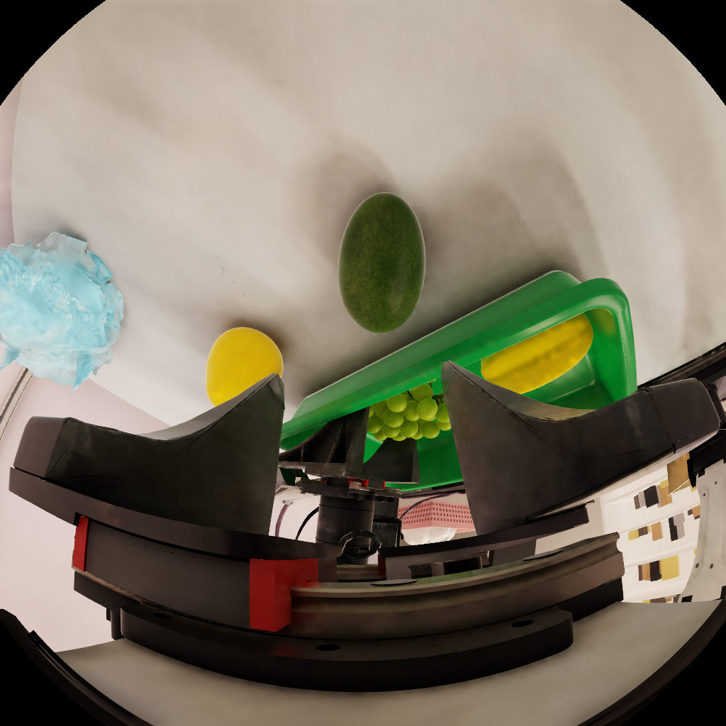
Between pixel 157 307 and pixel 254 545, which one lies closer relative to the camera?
pixel 254 545

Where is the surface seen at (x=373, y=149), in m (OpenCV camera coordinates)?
(0.006, -0.126, 0.151)

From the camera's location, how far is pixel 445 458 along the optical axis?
424mm

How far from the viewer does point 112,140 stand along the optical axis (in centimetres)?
13.1

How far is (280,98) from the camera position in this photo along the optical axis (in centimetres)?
12.6

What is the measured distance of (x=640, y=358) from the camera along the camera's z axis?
0.254m

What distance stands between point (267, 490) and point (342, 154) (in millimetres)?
184

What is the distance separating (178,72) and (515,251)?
261 millimetres

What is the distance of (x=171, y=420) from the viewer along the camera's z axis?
1.746 ft

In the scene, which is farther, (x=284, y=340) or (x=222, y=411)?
(x=284, y=340)

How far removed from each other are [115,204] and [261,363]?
0.657ft

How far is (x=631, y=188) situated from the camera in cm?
12.8

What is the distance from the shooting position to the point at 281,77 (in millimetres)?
115

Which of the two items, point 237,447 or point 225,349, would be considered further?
point 225,349

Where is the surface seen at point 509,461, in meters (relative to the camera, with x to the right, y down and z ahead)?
(0.042, 0.028, 0.077)

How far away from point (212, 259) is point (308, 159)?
0.395 ft

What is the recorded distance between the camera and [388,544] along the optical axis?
0.495 metres
